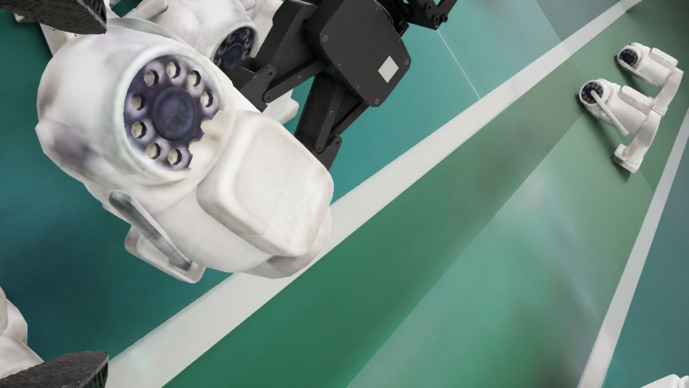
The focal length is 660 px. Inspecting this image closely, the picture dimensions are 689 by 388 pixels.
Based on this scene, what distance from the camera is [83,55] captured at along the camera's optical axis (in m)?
0.267

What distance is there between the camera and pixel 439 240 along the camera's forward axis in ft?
2.844

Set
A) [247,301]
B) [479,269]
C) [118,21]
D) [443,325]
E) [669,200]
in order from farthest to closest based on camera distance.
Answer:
[669,200], [479,269], [443,325], [247,301], [118,21]

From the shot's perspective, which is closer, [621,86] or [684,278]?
[684,278]

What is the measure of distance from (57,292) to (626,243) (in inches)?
44.58

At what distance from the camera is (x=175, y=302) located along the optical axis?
0.554 m

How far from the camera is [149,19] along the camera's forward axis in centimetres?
46.0

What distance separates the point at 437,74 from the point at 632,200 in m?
0.657

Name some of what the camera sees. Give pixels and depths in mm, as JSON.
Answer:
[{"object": "white rail", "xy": [229, 301], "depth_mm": 592}]

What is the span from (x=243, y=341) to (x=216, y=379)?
45 millimetres

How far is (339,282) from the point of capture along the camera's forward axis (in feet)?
2.308

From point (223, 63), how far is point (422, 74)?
58.3 centimetres

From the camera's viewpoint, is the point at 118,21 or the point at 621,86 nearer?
the point at 118,21

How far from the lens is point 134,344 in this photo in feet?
1.686

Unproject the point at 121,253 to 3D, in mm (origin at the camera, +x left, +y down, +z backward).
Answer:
(181, 48, -538)

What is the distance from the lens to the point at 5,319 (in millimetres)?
348

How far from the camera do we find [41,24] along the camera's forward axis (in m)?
0.561

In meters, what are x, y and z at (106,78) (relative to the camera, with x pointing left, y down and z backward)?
(0.093, -0.045, -0.259)
